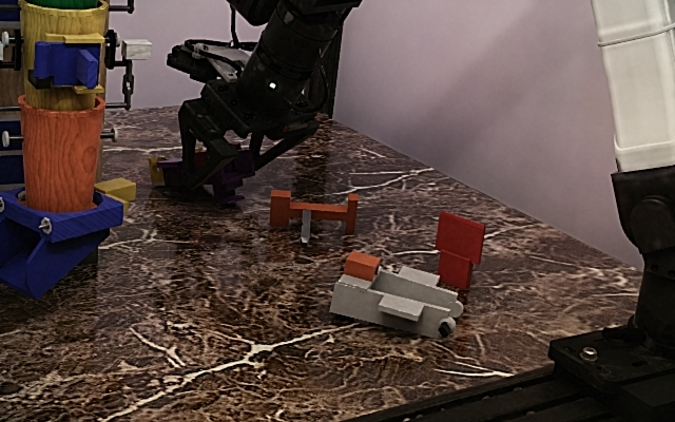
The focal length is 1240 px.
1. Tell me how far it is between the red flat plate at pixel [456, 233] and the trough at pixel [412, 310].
13.4cm
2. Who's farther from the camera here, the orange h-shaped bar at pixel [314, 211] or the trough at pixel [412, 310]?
the orange h-shaped bar
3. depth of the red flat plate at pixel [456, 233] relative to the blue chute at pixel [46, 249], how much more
17.8cm
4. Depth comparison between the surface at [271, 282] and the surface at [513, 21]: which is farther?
the surface at [513, 21]
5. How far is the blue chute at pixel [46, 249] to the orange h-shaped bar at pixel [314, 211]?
32.1cm
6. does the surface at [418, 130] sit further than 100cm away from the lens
yep
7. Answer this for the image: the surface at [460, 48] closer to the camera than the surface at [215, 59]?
nope
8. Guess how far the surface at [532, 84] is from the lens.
133.8cm
